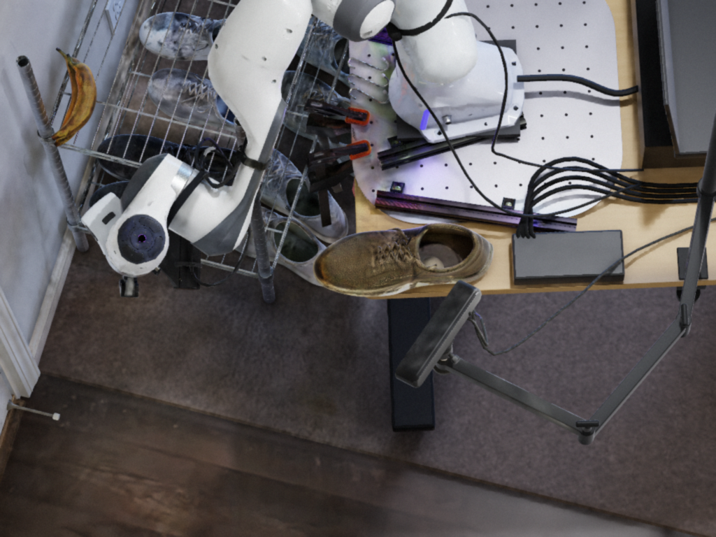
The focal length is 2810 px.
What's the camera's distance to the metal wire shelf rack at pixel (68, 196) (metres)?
~5.18 metres
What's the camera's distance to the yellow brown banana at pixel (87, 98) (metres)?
~4.87 metres
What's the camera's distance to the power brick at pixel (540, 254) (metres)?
~4.54 metres
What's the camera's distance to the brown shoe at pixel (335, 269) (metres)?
~4.52 metres
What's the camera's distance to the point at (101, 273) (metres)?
~5.44 metres
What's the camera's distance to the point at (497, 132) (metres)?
~4.41 metres
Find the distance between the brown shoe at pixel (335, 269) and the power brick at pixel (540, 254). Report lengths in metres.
~0.33 metres
